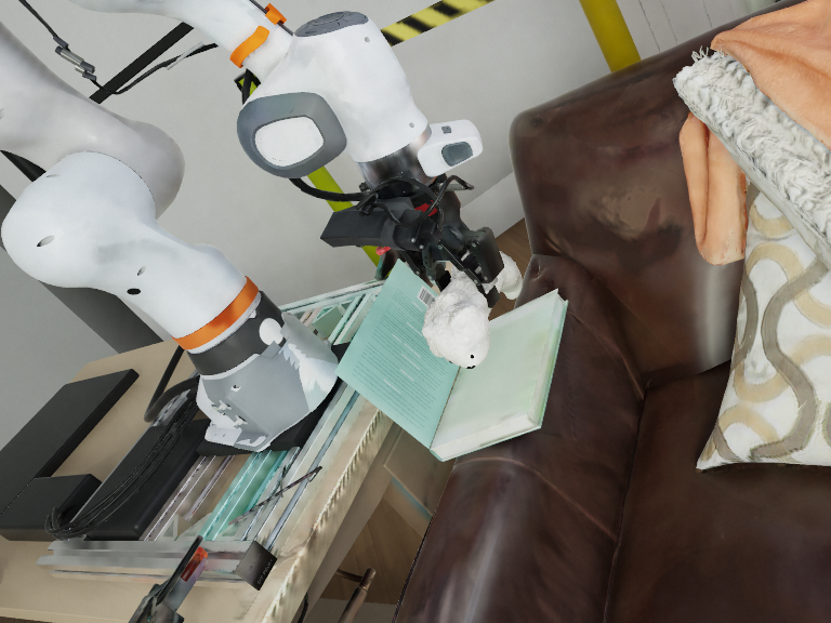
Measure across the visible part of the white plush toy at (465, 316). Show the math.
True size ≈ 8.7 cm
Edge pixels: (442, 356), (480, 293)
Size in pixels = √((480 - 442)² + (356 - 293)²) = 74 px
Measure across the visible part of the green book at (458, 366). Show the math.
True size ≈ 25.4 cm
Edge pixels: (350, 343), (550, 386)
Size in pixels = √((550 - 350)² + (386 - 343)²) = 205 px
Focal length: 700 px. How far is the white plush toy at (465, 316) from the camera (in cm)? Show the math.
Depth = focal length · true size / size in pixels = 700 · 8.7 / 74 = 82.3 cm
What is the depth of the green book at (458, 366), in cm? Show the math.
Depth = focal length · true size / size in pixels = 700 · 25.4 / 205 = 86.7 cm
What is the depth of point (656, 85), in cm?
99.0
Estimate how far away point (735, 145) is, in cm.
72.1
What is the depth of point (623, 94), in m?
1.021
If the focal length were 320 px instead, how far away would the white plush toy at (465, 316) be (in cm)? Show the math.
Depth = focal length · true size / size in pixels = 320 · 8.7 / 74 = 37.6 cm
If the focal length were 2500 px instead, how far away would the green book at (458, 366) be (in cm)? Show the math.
Depth = focal length · true size / size in pixels = 2500 · 25.4 / 205 = 309.8 cm
